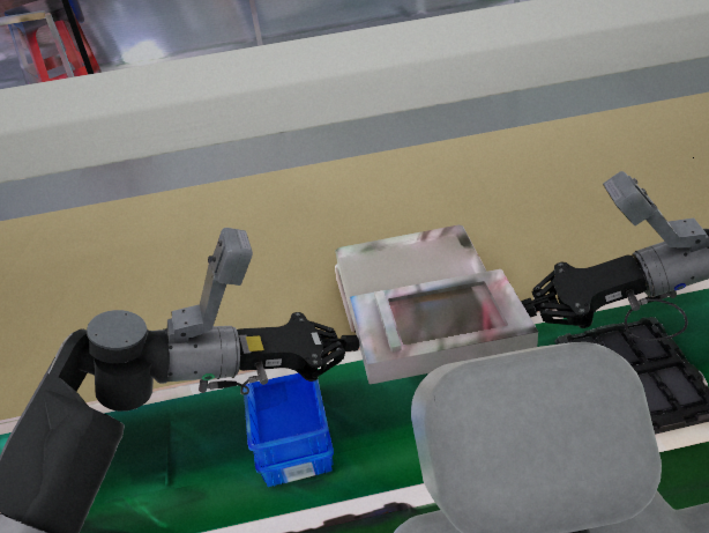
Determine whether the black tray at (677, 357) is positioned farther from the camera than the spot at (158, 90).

Yes

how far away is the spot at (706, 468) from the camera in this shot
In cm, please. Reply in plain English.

About 117.6 cm from the camera.

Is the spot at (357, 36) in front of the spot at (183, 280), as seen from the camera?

Yes

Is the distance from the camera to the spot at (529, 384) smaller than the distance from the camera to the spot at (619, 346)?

Yes

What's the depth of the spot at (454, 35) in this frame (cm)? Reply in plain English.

Depth: 45.1 cm.

